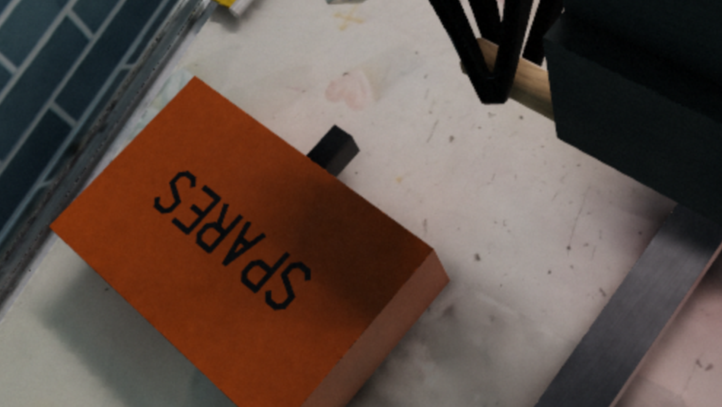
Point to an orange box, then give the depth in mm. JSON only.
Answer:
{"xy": [286, 296], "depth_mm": 519}

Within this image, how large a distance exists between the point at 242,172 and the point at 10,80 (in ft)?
0.731

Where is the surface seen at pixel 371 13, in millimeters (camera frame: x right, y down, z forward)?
(8, -143, 662)

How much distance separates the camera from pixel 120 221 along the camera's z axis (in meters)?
0.576

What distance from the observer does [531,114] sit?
0.586m

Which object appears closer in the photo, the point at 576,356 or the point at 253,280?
the point at 576,356

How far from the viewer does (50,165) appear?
0.734 m

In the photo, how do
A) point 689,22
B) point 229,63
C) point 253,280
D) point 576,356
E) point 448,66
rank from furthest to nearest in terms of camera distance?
point 229,63, point 448,66, point 253,280, point 576,356, point 689,22

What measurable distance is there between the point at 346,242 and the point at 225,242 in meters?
0.079

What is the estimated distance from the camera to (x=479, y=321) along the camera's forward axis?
0.534 metres

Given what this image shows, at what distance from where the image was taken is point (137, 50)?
0.761 m

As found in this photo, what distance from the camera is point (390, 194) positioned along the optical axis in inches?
23.22

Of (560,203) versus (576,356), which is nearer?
(576,356)

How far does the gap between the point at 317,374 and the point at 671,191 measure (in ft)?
0.754

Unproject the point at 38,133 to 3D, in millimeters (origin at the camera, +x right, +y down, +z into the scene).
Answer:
(-254, -55, 711)

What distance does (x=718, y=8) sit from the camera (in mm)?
264

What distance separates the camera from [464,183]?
57.8cm

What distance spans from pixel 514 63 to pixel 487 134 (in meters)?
0.194
